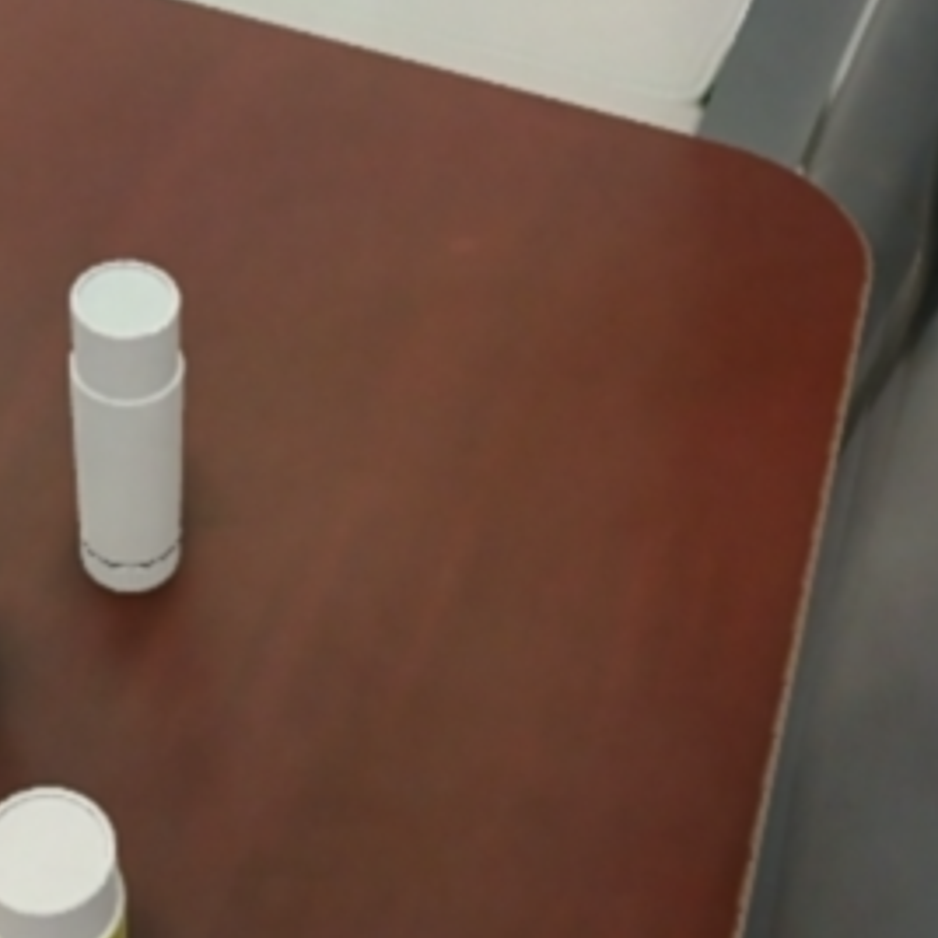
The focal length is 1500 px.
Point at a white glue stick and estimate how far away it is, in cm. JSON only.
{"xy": [131, 540], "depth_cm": 35.9}
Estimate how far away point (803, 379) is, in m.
0.433
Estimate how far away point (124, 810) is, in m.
0.344
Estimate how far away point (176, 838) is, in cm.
34.1
